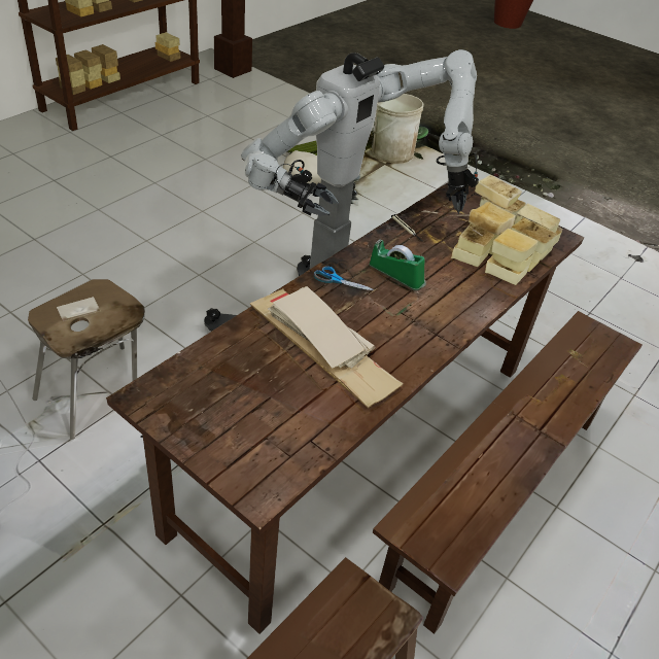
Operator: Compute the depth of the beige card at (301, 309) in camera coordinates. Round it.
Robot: 2.3 meters.
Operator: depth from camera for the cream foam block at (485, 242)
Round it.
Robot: 2.6 meters.
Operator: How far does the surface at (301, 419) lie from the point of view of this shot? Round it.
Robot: 2.0 meters.
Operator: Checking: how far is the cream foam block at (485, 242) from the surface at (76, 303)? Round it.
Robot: 1.6 meters.
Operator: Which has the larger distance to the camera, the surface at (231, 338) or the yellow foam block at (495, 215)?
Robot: The yellow foam block at (495, 215).
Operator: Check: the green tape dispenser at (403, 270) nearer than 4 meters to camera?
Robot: Yes.
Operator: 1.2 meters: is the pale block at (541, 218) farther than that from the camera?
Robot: Yes.
